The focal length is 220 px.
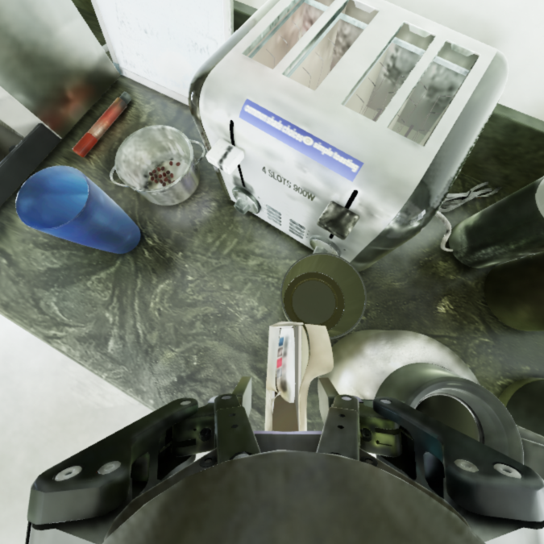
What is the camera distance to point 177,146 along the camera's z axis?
1.337 ft

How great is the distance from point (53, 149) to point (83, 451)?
1.925 feet

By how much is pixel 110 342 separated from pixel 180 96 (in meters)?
0.466

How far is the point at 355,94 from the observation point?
243mm

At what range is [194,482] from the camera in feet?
0.099

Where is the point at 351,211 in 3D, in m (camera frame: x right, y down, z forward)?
(0.080, -0.059, 0.214)

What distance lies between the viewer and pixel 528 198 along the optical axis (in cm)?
24.4

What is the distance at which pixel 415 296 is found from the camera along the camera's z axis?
340 mm

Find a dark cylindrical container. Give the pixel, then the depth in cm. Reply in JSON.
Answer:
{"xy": [479, 236], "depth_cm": 30.3}

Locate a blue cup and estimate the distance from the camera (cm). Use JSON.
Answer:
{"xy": [47, 206], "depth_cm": 31.0}

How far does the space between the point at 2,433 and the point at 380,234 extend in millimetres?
1870

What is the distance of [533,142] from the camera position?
304 millimetres

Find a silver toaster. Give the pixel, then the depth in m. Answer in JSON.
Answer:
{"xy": [281, 101], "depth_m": 0.211}

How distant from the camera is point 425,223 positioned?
0.196 metres

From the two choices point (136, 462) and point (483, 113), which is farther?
point (483, 113)

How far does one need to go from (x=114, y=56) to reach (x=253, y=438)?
26.79 inches

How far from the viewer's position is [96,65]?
1.427ft

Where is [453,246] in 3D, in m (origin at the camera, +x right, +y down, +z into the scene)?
(0.302, -0.042, 0.348)

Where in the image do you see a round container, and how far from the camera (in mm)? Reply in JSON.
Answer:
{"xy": [161, 143], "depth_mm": 404}

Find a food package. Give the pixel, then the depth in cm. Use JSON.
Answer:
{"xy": [287, 346], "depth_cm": 16.4}

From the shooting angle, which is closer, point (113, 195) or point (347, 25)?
point (347, 25)

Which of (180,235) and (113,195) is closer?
(180,235)
